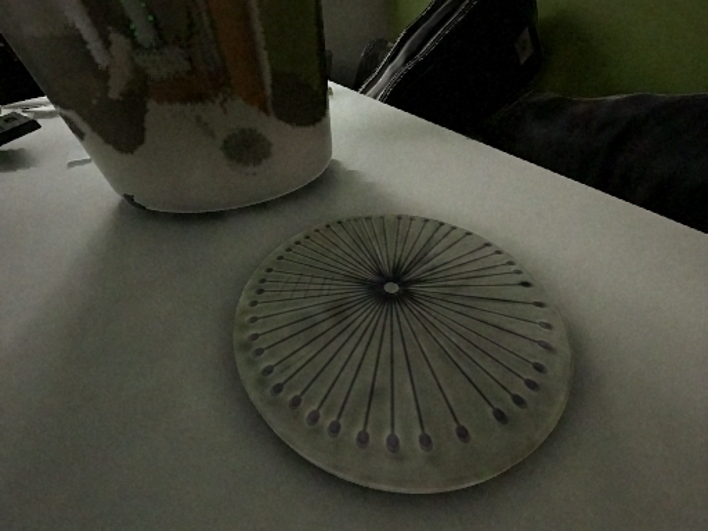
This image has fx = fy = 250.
Operator: More than 11 inches between the camera and the point at 526,154?
Robot: yep
Operator: which of the point at 278,183 and the point at 533,501 does the camera see from farther away
Robot: the point at 278,183
Operator: Who's farther from the camera here, the point at 14,54 or the point at 531,376?
Robot: the point at 14,54
Operator: What depth would a depth sensor at the camera report for the point at 368,115? No need to be exact. Spell it out.
Robot: fourteen inches
Operator: Compute the depth of the point at 600,119 in camera coordinates. No need to be exact. Spell it out.
Robot: eighteen inches
Operator: Say how far the round patterned disc at 426,369 is from the point at 368,115. No need to be exact. Spell it out.
Robot: fourteen inches
Operator: How distant is the point at 526,154 from the point at 533,501? No need to be exact. Spell it out.
Robot: twenty-seven inches
